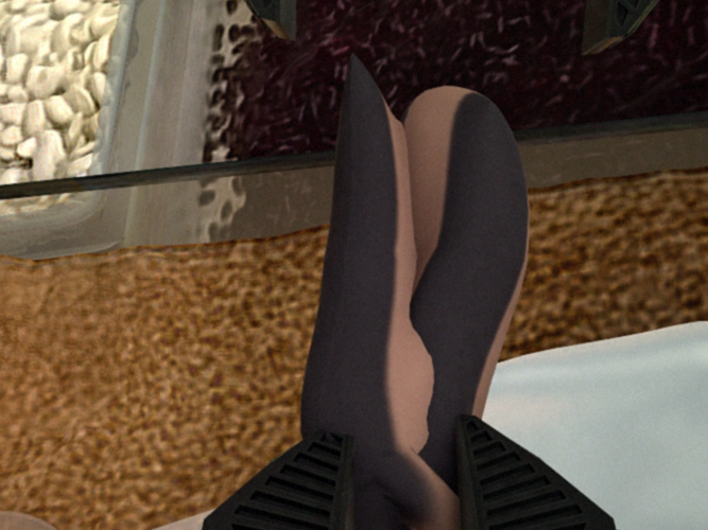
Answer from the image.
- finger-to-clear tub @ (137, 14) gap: 0.442 meters
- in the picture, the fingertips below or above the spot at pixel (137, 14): below
